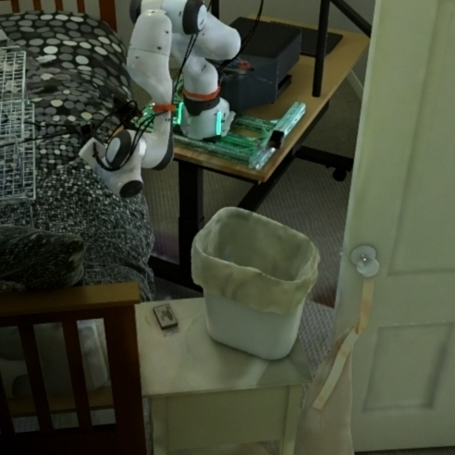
Prompt: Judging by the image, how wide do you think the white bin at 272,268 is?
A) 0.9 feet
B) 1.8 feet
C) 0.4 feet
D) 0.2 feet
Response: A

Prompt: Compare the depth of the bag at 328,424 and the bedside cabinet. Which is farther?
A) the bag
B) the bedside cabinet
Response: A

